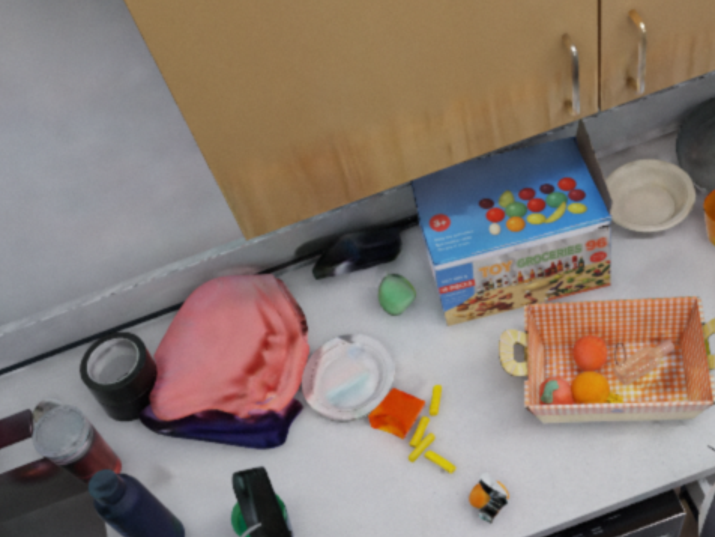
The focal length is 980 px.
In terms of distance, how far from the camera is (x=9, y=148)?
1426mm

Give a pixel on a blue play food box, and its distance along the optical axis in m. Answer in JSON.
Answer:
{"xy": [499, 242], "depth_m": 1.492}

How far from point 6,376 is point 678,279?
46.42 inches

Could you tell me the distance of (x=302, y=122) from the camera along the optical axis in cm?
106.2

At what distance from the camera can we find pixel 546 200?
59.83 inches

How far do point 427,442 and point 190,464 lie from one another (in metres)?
0.390

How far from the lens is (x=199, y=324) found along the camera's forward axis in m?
1.661

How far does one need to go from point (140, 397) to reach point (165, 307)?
0.199m

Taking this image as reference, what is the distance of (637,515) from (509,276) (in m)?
0.414

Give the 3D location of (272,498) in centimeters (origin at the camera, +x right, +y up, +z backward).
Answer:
(-9.7, -26.3, -112.1)

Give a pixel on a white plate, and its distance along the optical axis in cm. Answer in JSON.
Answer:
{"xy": [329, 387], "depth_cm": 161.8}

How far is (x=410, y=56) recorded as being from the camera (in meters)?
1.033

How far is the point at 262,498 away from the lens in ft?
3.668

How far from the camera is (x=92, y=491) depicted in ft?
4.436

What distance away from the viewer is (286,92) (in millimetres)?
1024

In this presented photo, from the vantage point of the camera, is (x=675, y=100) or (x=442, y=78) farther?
(x=675, y=100)

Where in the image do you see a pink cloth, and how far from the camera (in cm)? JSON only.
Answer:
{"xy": [257, 346], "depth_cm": 165.4}

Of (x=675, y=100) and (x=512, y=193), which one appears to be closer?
(x=512, y=193)

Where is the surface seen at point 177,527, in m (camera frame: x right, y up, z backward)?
(-0.274, -0.395, -1.498)
